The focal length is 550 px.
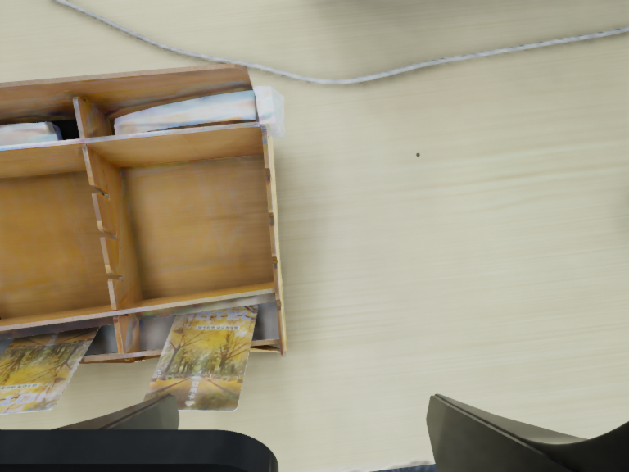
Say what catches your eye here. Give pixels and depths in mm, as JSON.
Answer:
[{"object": "light grey cable", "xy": [477, 55], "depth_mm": 436}, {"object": "yellow card", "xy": [191, 374], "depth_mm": 319}]

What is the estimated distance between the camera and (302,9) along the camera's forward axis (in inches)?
17.51

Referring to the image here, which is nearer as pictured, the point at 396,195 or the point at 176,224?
the point at 176,224

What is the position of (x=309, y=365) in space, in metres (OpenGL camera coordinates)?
(-0.004, -0.095, -0.401)

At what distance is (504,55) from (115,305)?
1.145 feet

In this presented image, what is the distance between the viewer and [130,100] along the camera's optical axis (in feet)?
1.045

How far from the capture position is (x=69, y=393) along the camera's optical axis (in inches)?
15.62

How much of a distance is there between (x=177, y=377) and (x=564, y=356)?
0.913 ft

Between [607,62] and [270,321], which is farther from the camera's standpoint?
[607,62]

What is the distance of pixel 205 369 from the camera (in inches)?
12.68

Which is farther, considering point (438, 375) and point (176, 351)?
point (438, 375)

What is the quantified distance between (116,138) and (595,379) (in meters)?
0.367

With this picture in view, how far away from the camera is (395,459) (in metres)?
0.392

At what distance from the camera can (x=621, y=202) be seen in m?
0.422

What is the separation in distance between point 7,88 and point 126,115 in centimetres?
6.2

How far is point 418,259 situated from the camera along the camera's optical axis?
0.414 metres

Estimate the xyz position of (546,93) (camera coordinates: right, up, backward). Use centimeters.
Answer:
(18.5, 11.4, -43.6)

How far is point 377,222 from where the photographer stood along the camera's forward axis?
0.418 meters
